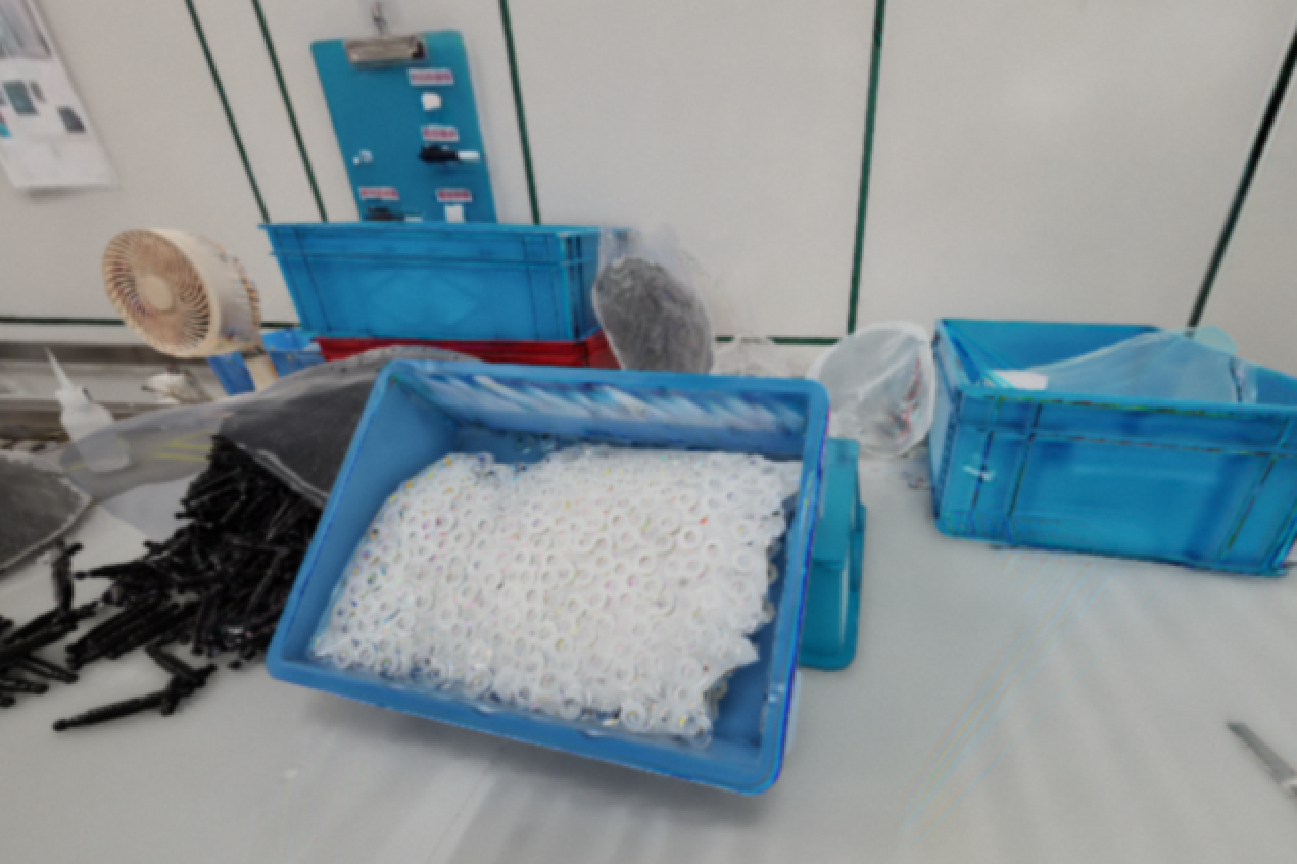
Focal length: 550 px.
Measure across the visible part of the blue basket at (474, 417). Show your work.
True size ≈ 17.0 cm
Edge pixels: (519, 738), (607, 369)
Size in the image = √((607 - 519)² + (738 - 369)²) = 379 px
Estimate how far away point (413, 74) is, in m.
0.729
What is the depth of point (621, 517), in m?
0.272
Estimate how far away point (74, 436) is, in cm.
55.7
